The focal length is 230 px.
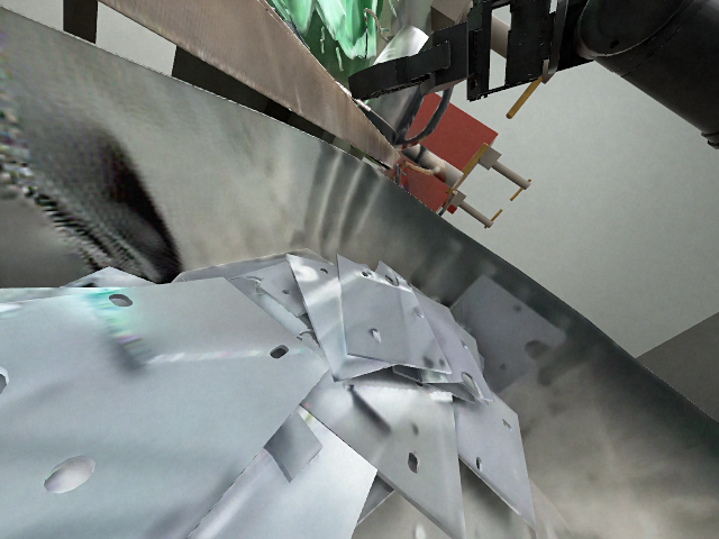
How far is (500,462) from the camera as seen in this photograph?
116mm

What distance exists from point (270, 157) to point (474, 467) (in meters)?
0.19

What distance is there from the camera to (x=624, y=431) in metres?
0.16

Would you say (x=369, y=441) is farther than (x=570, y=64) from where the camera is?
No

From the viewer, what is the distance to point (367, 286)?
129 millimetres

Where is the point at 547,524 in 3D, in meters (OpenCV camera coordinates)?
(0.130, 0.176, 0.157)

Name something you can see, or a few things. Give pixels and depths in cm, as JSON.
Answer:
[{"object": "loose grey plate", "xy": [331, 332], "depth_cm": 9.2}]

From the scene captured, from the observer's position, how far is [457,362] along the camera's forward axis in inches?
5.17

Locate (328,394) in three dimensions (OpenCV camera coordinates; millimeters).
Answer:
(-11, 43, 79)

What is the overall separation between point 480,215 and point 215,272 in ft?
6.81

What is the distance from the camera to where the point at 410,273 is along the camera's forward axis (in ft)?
0.63

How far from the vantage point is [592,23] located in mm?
246

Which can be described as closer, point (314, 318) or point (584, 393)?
point (314, 318)

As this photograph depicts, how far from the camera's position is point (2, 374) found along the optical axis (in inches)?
1.49

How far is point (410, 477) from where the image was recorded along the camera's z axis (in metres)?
0.07

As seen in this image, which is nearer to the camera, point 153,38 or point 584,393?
point 584,393

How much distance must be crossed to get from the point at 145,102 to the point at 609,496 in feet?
1.13
